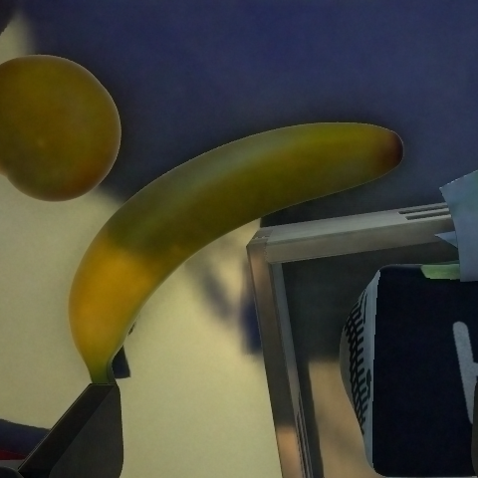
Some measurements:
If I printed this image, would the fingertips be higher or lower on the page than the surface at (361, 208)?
Lower

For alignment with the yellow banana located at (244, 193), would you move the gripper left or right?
Left

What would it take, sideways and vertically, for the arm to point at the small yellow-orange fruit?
3.8 inches to the left; 2.7 inches up

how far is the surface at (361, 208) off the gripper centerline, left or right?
1.2 inches to the right

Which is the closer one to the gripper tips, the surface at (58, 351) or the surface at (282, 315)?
The surface at (282, 315)

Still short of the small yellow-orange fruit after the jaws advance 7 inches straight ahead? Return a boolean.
False

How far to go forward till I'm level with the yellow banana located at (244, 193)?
4.0 inches

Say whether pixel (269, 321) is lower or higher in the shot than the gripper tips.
Higher

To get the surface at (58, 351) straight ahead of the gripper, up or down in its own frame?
Down

